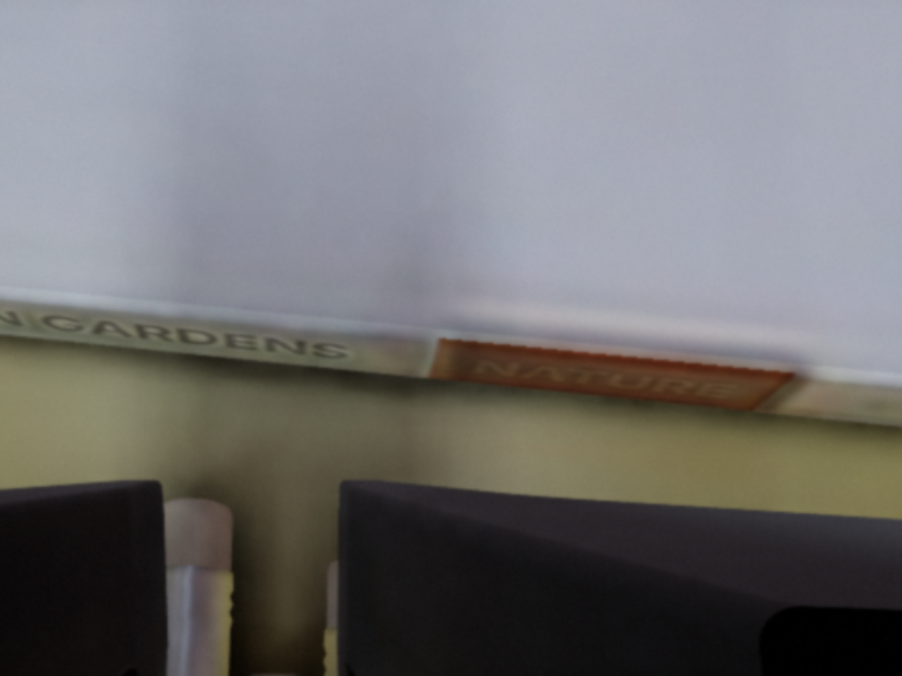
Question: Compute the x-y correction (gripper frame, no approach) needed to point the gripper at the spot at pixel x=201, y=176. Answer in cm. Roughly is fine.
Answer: left by 1cm, up by 2cm

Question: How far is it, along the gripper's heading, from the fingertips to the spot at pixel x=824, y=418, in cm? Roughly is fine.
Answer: 3cm

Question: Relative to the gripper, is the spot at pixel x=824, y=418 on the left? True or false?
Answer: false

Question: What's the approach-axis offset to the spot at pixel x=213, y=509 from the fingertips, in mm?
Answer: 25mm

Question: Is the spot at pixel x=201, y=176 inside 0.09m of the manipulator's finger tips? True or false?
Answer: true

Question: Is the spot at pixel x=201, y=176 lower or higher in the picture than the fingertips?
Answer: higher

